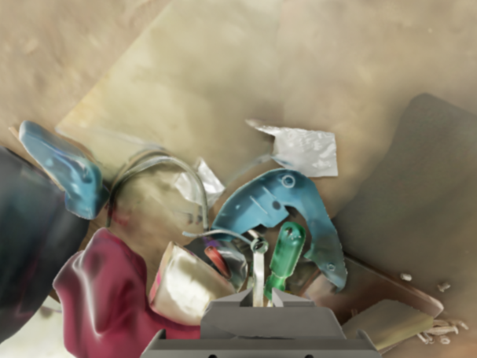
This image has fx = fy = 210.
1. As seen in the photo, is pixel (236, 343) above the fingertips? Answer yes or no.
no
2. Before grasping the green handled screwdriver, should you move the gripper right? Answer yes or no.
yes
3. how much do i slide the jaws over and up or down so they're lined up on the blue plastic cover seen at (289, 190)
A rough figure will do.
3 cm right and 9 cm up
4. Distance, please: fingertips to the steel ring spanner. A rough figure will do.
4 cm
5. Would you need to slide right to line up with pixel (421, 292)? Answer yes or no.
yes
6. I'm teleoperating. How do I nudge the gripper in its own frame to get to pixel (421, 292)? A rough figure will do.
16 cm right, 1 cm down and 3 cm forward
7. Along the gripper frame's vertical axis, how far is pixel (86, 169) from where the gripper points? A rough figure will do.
12 cm up
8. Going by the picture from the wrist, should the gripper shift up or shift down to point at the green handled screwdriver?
up
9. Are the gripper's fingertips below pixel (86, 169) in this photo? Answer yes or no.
yes
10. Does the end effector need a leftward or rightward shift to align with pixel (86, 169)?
left
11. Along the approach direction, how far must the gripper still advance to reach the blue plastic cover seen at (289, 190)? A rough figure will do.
2 cm
